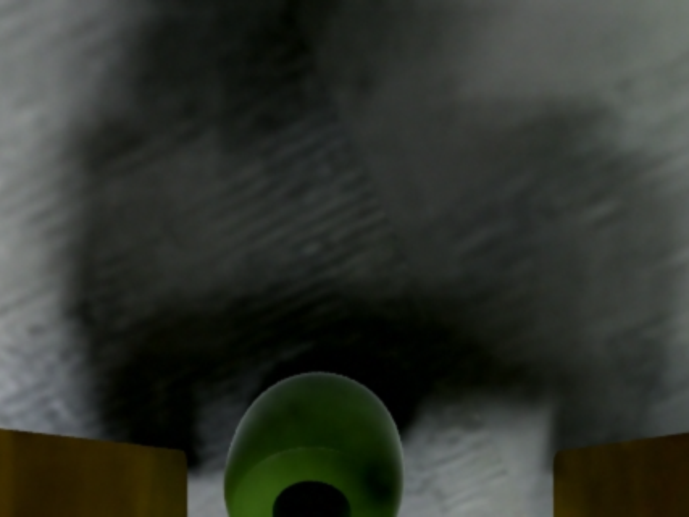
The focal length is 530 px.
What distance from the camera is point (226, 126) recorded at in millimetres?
81

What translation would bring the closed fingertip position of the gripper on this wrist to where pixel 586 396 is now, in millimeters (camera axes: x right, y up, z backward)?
(39, 13, -5)

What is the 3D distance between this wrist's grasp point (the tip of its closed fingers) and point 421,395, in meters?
0.017

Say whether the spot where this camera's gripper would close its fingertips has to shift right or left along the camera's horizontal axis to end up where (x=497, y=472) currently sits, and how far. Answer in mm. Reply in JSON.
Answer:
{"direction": "right", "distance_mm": 24}

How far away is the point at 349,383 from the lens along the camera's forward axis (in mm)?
88

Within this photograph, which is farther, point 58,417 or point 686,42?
point 58,417

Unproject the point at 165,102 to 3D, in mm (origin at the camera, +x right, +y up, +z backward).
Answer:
(-26, 23, -80)

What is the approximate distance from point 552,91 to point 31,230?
0.083m

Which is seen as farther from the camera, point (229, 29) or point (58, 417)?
point (58, 417)

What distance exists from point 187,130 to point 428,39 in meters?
0.038

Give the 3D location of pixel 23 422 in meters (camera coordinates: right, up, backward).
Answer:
(-0.057, -0.029, -0.098)

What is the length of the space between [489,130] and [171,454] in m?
0.069

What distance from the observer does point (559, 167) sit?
0.268 feet

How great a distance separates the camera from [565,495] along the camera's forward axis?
83mm

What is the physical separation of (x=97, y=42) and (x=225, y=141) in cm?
2.2

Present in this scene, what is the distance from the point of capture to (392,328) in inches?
3.57

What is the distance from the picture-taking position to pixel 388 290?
3.48 inches

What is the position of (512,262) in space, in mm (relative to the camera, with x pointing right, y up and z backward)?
(27, -1, -87)

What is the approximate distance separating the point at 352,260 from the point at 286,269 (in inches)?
0.43

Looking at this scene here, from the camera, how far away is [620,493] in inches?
2.51

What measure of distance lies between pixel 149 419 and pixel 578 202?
0.082m

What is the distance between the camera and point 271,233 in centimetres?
8.6

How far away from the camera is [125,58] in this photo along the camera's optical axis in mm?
78
